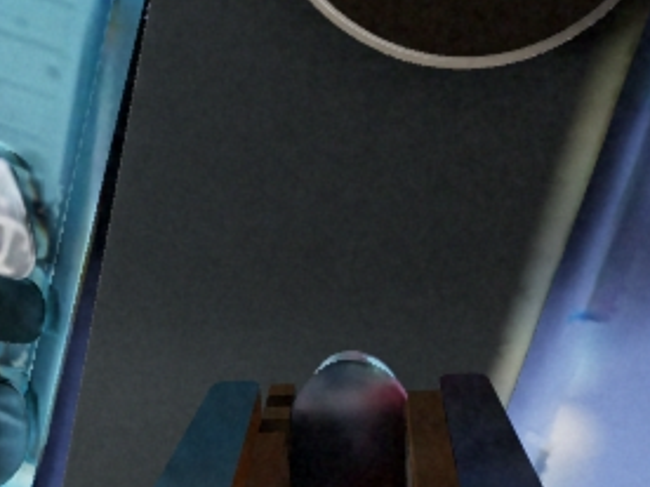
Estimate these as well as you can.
**Question:** How far off is the point at (151,377) from the point at (34,264)?
A) 2.4 centimeters B) 1.3 centimeters
**Answer:** A)

**Question:** If you measured straight from the point at (314,318) to the point at (460,347) with a ruler, what would you get?
A) 2.2 centimeters B) 1.2 centimeters
**Answer:** A)

**Question:** How far away from the viewer does the point at (255,198) sit?
A) 5.4 centimeters B) 7.9 centimeters C) 11.8 centimeters D) 3.6 centimeters
**Answer:** C)

